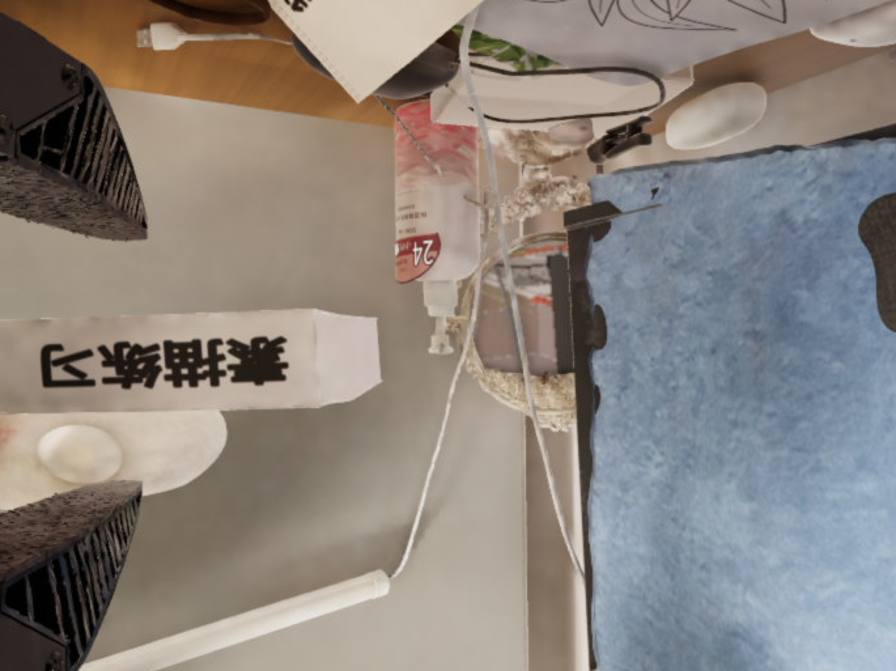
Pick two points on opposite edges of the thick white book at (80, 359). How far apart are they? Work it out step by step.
Actual span ~ 2.2 cm
Edges: (79, 317), (82, 413)
Span in pixels = sqrt((82 - 79)**2 + (413 - 317)**2) = 96 px
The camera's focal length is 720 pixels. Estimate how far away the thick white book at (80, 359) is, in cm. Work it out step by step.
Depth = focal length * actual span / span in pixels = 720 * 2.2 / 96 = 16.5 cm
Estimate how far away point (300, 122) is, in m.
0.581
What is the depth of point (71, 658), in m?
0.140
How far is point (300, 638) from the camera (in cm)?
55.5
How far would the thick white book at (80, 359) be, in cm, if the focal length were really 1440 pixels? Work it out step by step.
Depth = focal length * actual span / span in pixels = 1440 * 2.2 / 96 = 33.0 cm
